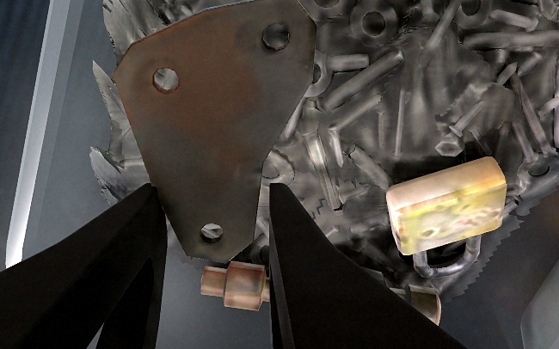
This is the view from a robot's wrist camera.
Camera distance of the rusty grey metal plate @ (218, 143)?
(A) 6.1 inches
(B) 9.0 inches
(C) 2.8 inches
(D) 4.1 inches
D

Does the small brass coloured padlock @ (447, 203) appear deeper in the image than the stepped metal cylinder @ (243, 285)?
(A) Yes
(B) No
B

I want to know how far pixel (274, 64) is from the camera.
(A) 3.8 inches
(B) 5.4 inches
A

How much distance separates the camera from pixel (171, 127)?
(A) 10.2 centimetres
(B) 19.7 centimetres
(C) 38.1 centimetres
A

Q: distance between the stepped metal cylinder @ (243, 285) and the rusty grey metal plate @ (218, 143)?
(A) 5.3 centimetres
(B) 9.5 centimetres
B

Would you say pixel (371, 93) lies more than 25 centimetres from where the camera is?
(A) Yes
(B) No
B

